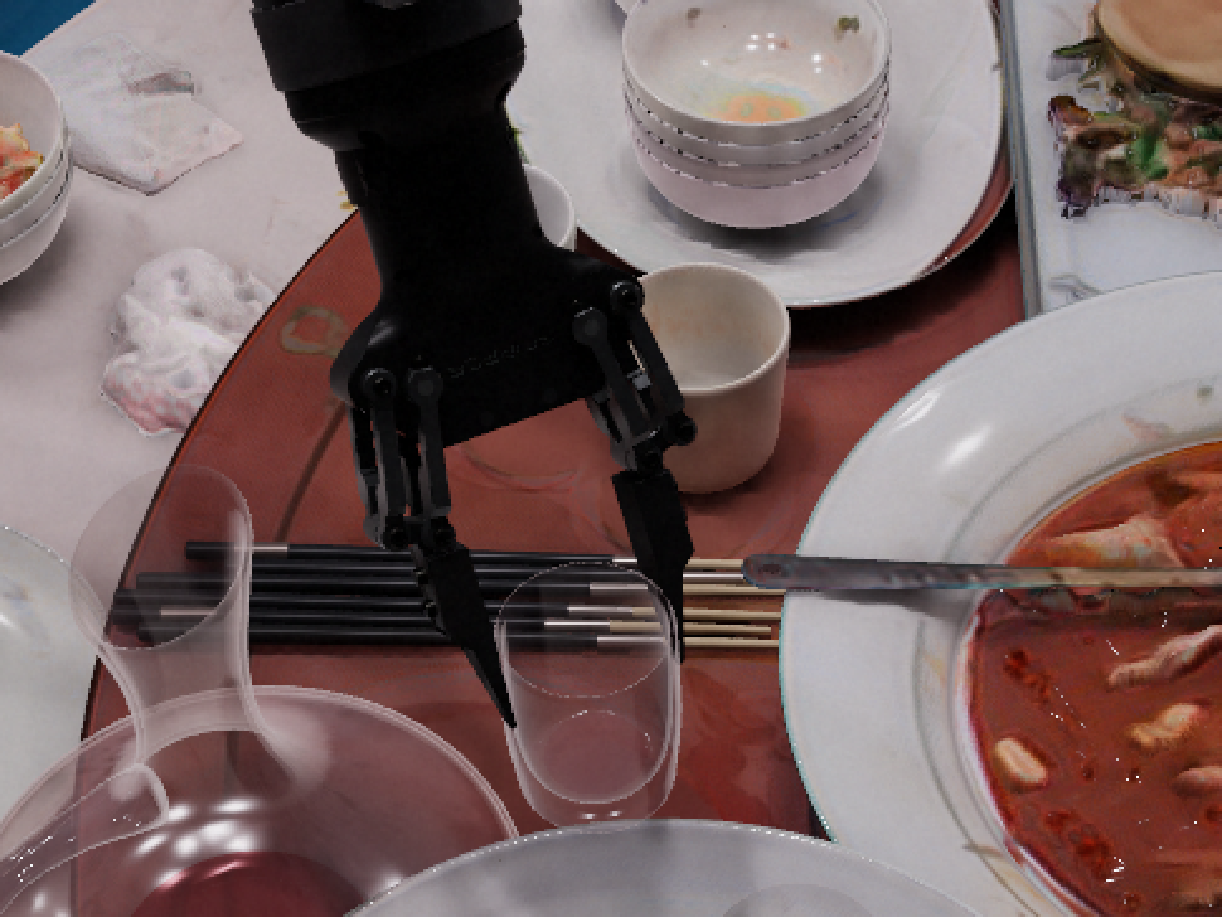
(1) how long is the small glass at pixel (x=558, y=676)
Use mm. Digits only.
Solution: 84
(2) how far is the steel soup ladle at pixel (x=769, y=570) from the small glass at pixel (x=558, y=676) in real life
Use mm. Digits only.
Solution: 170
(3) width of the small glass at pixel (x=558, y=676), in mm? Digits only.
Solution: 51
(4) How far away from the viewer does the steel soup ladle at pixel (x=769, y=570) sit, in mm? Digits only.
Solution: 1153
